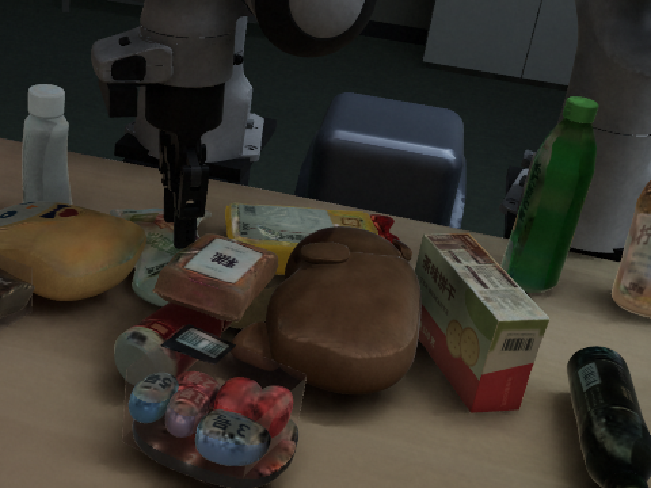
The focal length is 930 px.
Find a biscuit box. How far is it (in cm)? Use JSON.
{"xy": [460, 320], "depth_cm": 81.1}
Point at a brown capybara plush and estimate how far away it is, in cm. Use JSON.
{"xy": [320, 328], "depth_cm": 76.8}
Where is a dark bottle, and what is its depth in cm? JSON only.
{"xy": [605, 438], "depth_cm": 70.4}
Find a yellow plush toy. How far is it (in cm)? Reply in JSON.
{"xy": [96, 254], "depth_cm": 86.3}
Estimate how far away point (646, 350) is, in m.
0.917
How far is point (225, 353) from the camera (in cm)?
71.5
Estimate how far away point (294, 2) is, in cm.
73.1
